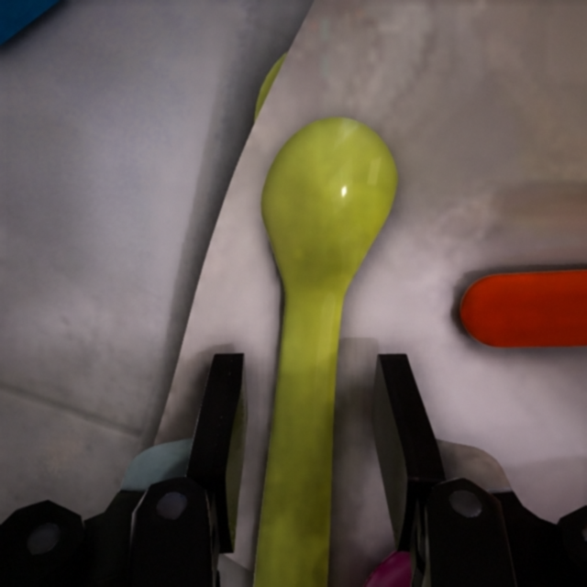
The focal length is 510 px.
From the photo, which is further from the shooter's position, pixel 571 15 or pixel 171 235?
pixel 171 235

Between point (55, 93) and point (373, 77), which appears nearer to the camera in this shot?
point (373, 77)

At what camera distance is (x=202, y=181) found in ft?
0.409

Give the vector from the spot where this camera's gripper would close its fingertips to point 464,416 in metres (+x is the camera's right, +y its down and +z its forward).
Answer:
(0.041, 0.010, 0.007)

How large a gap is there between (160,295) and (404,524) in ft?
0.251

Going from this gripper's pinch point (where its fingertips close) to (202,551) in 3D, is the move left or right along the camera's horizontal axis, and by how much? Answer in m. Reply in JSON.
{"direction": "left", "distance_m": 0.017}

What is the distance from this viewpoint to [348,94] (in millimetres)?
103

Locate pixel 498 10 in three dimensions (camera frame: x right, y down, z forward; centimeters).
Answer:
(3.7, -5.1, 9.0)

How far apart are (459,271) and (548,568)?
7.0 cm

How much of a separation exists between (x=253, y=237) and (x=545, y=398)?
86 mm

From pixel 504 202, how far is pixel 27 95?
0.377ft

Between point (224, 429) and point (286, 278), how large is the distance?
4.0 cm

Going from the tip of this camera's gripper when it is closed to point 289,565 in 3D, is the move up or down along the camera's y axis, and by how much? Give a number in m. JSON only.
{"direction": "down", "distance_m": 0.047}

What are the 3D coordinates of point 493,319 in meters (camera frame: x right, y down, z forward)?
(0.049, 0.006, 0.122)

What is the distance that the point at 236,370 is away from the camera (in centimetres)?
11.2

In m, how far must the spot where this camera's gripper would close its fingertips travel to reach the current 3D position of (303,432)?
0.012

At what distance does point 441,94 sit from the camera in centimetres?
10.1

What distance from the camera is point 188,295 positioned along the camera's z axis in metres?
0.128

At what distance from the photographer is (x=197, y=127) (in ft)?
0.404

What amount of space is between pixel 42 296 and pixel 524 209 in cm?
11.8

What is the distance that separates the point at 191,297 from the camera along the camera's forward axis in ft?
0.419

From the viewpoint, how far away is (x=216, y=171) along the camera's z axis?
12.5 centimetres

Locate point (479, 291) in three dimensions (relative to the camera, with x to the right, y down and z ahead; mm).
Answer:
(45, -1, 123)

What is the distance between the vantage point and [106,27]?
0.393 feet
